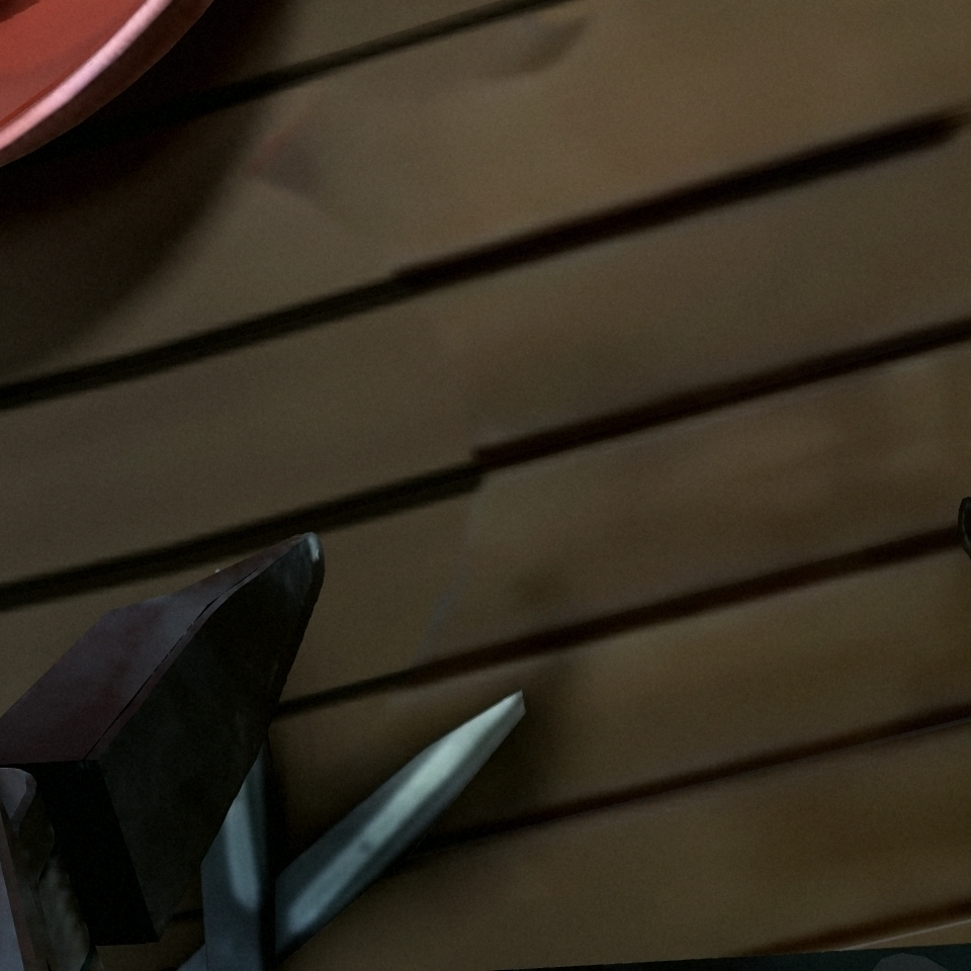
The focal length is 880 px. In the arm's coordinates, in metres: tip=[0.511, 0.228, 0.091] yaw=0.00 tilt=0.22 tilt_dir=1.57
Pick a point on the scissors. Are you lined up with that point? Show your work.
Scissors: pixel (241, 890)
Spot straight below the gripper: (616, 432)
Offset right in the image ≈ -0.127 m
Offset up in the image ≈ -0.138 m
Image right, in the arm's axes = (cos(yaw), sin(yaw)) = (cos(0.00), sin(0.00)) = (1.000, 0.000)
Image up, in the arm's axes = (-sin(yaw), cos(yaw)) = (0.000, 1.000)
Move = offset right · image right + offset up · image up = -0.127 · (1.000, 0.000) + (-0.138) · (0.000, 1.000) = (-0.127, -0.138) m
Goal = tip + move = (0.511, 0.228) + (-0.127, -0.138) = (0.384, 0.090) m
Length of the move = √((-0.127)² + (-0.138)²) = 0.188 m
Lined up (within 0.02 m)? 0.188 ≥ 0.02, so no
